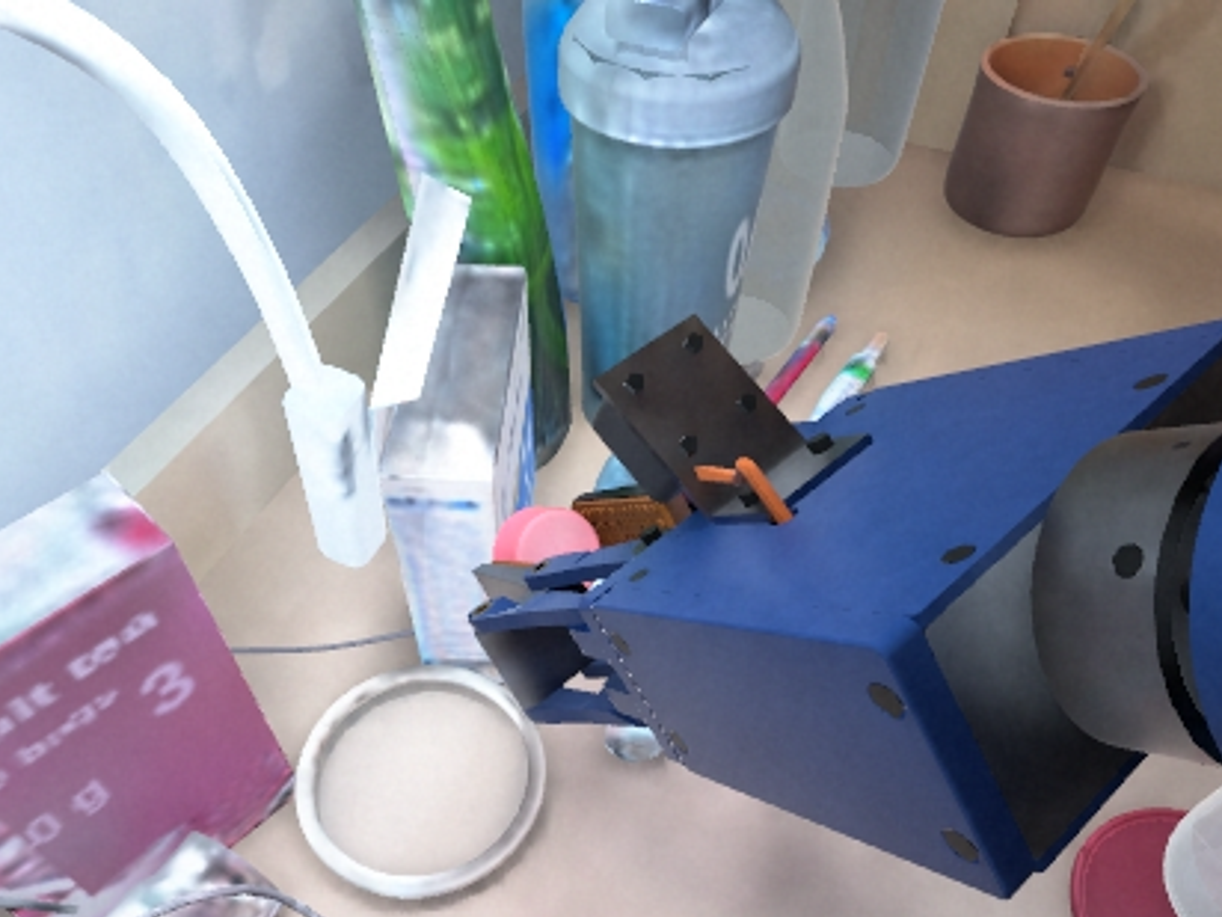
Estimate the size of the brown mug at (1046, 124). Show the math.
Actual size ≈ 12.9 cm
Opposite edges: (1009, 237), (1076, 35)
Apparent size = √((1076 − 1009)² + (237 − 35)²) = 213 px
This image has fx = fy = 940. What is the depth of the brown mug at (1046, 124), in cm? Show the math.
Distance = focal length × actual size ÷ apparent size = 940 × 12.9 ÷ 213 = 56.9 cm
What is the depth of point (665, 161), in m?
0.37
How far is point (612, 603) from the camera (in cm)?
16.8
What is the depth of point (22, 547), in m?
0.26
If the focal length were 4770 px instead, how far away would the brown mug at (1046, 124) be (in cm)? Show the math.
Distance = focal length × actual size ÷ apparent size = 4770 × 12.9 ÷ 213 = 288.9 cm
